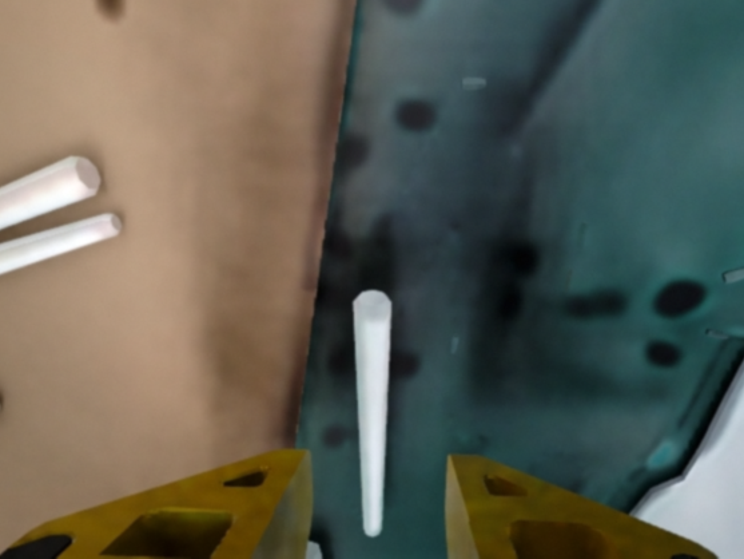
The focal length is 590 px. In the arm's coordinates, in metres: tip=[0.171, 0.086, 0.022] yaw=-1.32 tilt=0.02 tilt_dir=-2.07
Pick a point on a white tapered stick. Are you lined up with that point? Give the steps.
White tapered stick: at (377, 357)
Where the gripper would land: (378, 433)
Error right in the image ≈ 0.000 m
Error up in the image ≈ 0.016 m
Image right, in the arm's axes = (cos(yaw), sin(yaw)) = (cos(-1.32), sin(-1.32)) = (0.248, -0.969)
Image up, in the arm's axes = (-sin(yaw), cos(yaw)) = (0.969, 0.248)
Move = error right × image right + error up × image up = 0.000 × (0.248, -0.969) + 0.016 × (0.969, 0.248) = (0.016, 0.004) m
New position = tip + move = (0.171, 0.086) + (0.016, 0.004) = (0.187, 0.090) m
Distance to move = √(0.016² + 0.004²) = 0.016 m
Lined up (within 0.02 m)? 0.016 < 0.02, so yes
